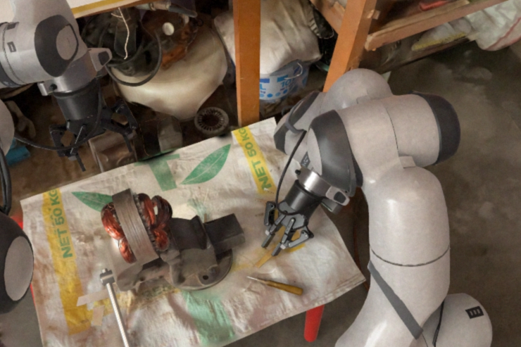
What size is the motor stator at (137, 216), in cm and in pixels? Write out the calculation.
True size ~ 13.4 cm
Edges: (122, 191), (158, 250)
Size in pixels = sqrt((158 - 122)**2 + (250 - 191)**2) = 69 px
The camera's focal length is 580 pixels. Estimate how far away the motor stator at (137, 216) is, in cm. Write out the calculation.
Distance from the camera = focal length * true size / size in pixels = 580 * 13.4 / 69 = 112.6 cm
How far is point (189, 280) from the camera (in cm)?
129.8
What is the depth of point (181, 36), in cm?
161.3
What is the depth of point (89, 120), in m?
1.06
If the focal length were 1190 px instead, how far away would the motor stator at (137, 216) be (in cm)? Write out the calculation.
Distance from the camera = focal length * true size / size in pixels = 1190 * 13.4 / 69 = 231.1 cm
